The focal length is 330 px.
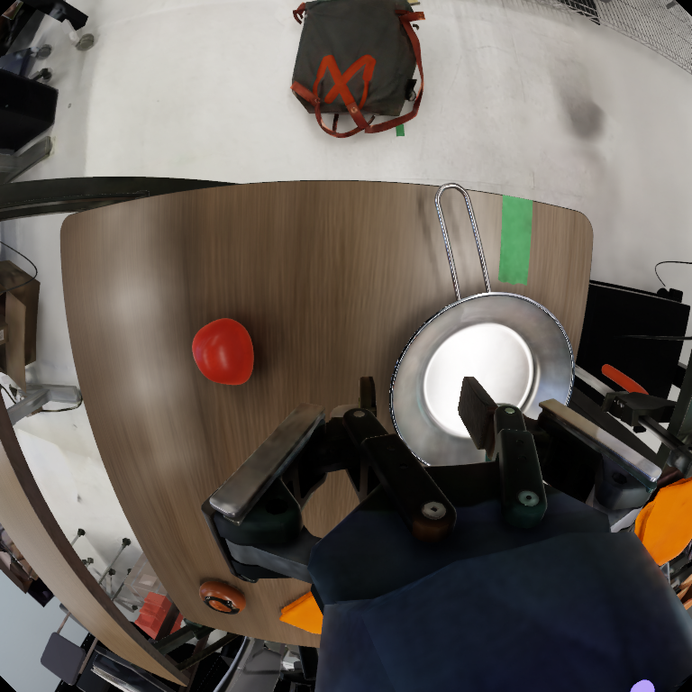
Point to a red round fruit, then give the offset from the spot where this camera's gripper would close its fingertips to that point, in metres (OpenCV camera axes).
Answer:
[227,350], offset (-0.111, -0.021, 0.025)

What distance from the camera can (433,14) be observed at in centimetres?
63.3

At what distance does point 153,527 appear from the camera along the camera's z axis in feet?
1.002

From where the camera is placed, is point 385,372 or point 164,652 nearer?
point 385,372

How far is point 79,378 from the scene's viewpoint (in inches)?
9.91

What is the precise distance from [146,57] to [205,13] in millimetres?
264

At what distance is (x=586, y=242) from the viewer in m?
0.191

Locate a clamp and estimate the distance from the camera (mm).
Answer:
[647,414], 227 mm

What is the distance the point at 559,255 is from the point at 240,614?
57.6cm

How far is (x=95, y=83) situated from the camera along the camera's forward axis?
28.21 inches

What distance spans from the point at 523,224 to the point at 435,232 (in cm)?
6.4

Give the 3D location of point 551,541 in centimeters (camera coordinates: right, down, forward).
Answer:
(3.0, 2.9, 3.6)

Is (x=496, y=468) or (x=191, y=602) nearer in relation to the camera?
(x=496, y=468)

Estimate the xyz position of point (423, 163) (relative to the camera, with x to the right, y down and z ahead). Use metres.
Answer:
(0.216, -0.505, 0.799)

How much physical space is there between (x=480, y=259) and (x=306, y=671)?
3.094ft

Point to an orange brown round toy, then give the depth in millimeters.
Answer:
(223,597), 304 millimeters

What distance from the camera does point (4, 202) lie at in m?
0.144

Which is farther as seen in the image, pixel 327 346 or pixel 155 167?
pixel 155 167

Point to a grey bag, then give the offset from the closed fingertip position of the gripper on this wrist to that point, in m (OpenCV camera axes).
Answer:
[359,40], offset (-0.003, -0.781, 0.397)

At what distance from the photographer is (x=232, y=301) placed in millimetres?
221

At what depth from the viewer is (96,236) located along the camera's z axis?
0.691ft
